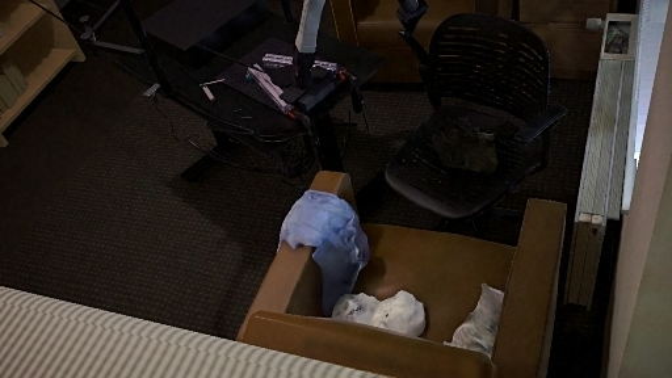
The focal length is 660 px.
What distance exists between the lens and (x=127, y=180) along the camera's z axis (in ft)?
11.00

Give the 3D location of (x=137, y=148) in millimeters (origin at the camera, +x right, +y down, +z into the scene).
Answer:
(-1066, -215, 3514)

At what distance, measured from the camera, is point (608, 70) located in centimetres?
232.6

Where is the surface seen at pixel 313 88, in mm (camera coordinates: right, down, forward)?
(-80, -349, 2277)

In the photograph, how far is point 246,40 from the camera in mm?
2668

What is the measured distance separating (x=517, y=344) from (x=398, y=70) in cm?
194.7

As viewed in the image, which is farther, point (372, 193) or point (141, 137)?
point (141, 137)

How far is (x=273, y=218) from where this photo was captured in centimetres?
297.3

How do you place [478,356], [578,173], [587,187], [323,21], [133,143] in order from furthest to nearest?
[323,21]
[133,143]
[578,173]
[587,187]
[478,356]

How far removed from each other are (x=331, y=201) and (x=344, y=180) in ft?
0.35

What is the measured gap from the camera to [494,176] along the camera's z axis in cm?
227.8

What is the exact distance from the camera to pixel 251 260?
2830 mm

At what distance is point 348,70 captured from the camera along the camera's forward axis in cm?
237.0

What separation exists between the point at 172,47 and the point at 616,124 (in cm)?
166.2

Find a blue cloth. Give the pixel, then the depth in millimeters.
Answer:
(334, 250), 1942 millimeters

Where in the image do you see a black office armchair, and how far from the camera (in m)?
(507, 181), 2.225 m

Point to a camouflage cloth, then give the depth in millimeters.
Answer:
(460, 147), 2315 millimeters

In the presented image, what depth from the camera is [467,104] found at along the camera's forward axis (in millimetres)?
3242

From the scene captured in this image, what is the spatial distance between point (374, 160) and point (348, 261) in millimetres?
1191

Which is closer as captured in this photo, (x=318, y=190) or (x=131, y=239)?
(x=318, y=190)
